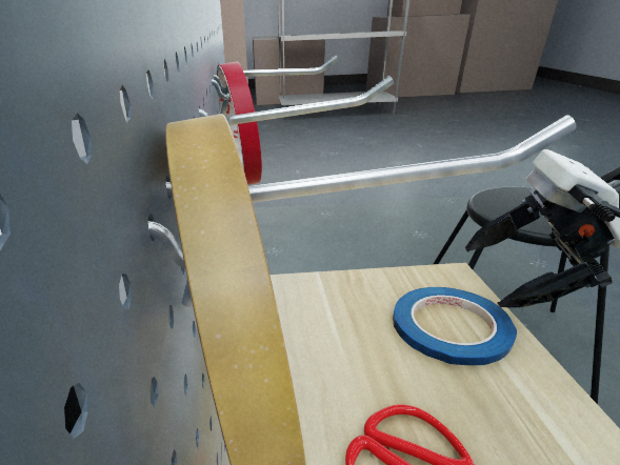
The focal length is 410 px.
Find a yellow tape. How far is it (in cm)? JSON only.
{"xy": [240, 326], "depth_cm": 6.7}
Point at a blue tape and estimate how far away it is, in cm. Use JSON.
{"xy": [422, 341], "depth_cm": 39.3}
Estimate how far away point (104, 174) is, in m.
0.06
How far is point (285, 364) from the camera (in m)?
0.07
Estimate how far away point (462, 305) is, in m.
0.45
